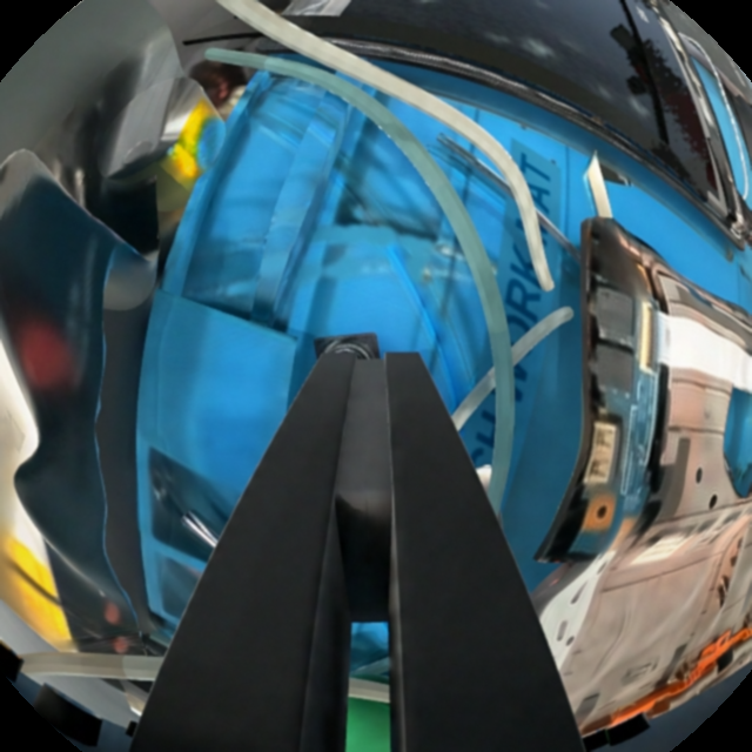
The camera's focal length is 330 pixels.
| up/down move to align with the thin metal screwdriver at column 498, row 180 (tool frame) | 2.3 inches up. |
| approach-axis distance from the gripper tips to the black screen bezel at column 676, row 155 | 1.6 inches. |
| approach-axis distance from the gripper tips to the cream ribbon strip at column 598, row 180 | 2.0 inches. |
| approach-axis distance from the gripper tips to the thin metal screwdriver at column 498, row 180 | 1.8 inches. |
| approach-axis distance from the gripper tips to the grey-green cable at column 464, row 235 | 0.7 inches. |
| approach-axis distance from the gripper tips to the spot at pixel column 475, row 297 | 1.4 inches. |
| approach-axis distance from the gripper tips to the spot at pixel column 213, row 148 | 1.7 inches. |
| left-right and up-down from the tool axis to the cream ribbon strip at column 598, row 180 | 3.3 inches right / 2.6 inches up. |
